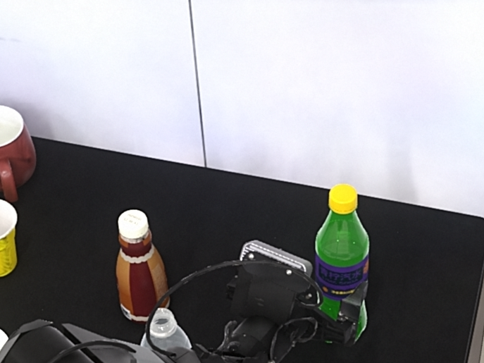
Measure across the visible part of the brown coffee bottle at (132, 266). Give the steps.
Real size ≈ 5.6 cm
Endpoints: (116, 269), (163, 263)
Size in pixels = √((163 − 116)² + (269 − 263)²) = 47 px
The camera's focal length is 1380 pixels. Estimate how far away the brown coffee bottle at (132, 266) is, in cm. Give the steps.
Depth = focal length × real size / size in pixels = 1380 × 5.6 / 47 = 164.4 cm
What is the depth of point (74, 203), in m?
1.837
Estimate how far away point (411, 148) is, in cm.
177.0
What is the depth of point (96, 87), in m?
1.820
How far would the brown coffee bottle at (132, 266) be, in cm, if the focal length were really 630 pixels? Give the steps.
Depth = focal length × real size / size in pixels = 630 × 5.6 / 47 = 75.1 cm
